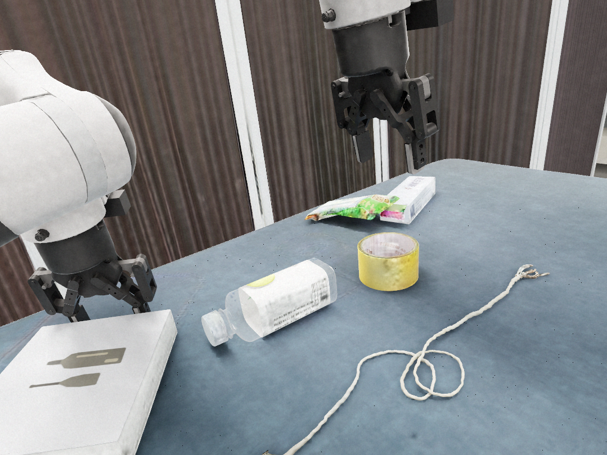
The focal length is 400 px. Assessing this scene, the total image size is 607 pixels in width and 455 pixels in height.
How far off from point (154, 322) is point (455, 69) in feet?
4.547

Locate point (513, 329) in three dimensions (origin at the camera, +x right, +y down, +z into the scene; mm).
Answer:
(252, 123, 469)

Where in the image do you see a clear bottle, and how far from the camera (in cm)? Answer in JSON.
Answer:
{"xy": [248, 318], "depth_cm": 47.6}

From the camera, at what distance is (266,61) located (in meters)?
1.161

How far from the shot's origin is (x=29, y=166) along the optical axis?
0.296 m

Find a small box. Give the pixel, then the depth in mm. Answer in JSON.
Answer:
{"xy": [419, 196], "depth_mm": 823}

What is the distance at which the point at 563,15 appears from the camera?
4.346 ft

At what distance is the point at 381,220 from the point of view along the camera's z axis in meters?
0.815

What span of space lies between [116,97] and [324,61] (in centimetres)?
66.0

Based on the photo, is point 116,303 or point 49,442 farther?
point 116,303

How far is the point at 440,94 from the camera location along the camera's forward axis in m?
1.486

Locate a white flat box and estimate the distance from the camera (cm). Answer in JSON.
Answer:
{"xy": [52, 399], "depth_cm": 39.2}

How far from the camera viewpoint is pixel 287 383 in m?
0.429

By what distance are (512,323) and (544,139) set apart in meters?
1.273

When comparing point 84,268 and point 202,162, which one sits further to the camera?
point 202,162

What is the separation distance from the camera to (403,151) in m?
1.586

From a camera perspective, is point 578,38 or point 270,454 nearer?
point 270,454

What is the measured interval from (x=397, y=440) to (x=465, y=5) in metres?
1.464

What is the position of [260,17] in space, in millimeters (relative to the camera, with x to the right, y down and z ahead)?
(-120, -581, 1115)

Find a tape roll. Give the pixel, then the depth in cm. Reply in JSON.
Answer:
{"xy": [400, 266], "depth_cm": 55.7}

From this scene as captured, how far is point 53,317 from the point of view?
605 mm
